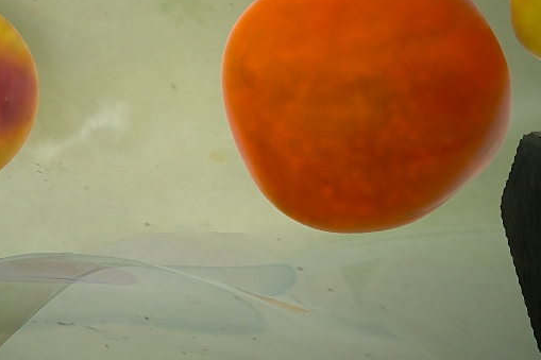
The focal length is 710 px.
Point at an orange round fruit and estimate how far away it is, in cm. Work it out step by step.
Position in the image: (319, 84)
Endpoints: (240, 155), (492, 30)
Span in the image = √((492 - 240)² + (155 - 30)²) = 281 px
True span ≈ 6.5 cm
Distance = focal length × true span / span in the image = 710 × 6.5 / 281 = 16.4 cm
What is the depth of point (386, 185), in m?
0.156
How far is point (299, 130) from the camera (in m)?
0.157
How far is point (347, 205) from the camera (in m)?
0.161
